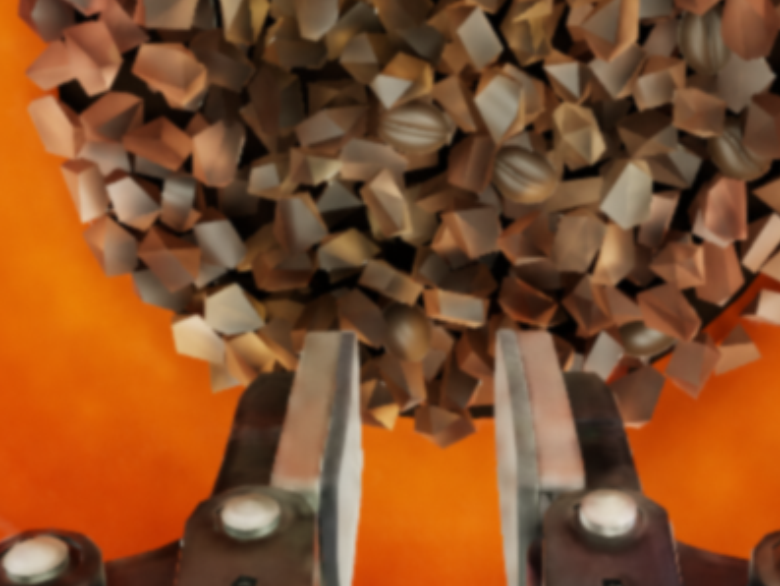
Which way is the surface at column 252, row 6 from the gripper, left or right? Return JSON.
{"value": "left"}
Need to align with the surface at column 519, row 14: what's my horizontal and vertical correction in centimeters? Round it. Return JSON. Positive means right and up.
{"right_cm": 1, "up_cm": 5}
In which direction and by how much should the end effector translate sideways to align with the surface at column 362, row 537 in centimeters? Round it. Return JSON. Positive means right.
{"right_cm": -1}
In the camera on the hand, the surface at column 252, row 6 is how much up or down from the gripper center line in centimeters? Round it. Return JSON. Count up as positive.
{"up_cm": 5}
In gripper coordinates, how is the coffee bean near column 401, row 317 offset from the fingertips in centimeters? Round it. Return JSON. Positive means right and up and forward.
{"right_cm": 0, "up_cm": 0, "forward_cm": 2}
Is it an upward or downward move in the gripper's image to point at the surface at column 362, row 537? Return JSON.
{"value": "down"}
